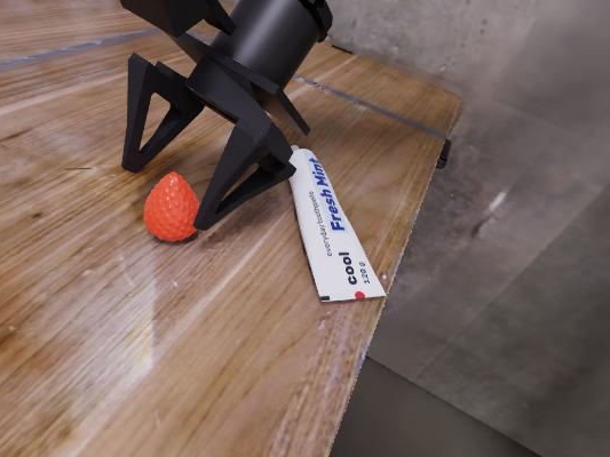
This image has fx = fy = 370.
Q: I want to know how far the orange-red dimpled toy seen at column 181, row 210 is from the camera. Give it in inches. A rough figure will do.
A: 10 inches.
Q: I want to know how far point column 134, row 184 is from the camera. Give it in inches. A rough figure will do.
A: 12 inches.
Q: I want to know how far point column 181, row 62 is from the camera. Give it in inches. A rough figure will do.
A: 21 inches.
Q: I want to know how far point column 171, row 0 is from the camera. Give it in inches. A rough figure will do.
A: 6 inches.
Q: I want to know how far point column 71, row 439 is from the camera. Give it in inches. A rough figure will do.
A: 7 inches.
Q: I want to know how far point column 512, row 173 is from the camera. Give it in inches. A rough figure will do.
A: 30 inches.
Q: Depth estimate for point column 587, row 293, please. Give it in inches. A rough figure will do.
A: 32 inches.
Q: How far is it from the orange-red dimpled toy seen at column 181, row 210 over to point column 171, row 0? Give it in inches. A rough figure will do.
A: 5 inches.
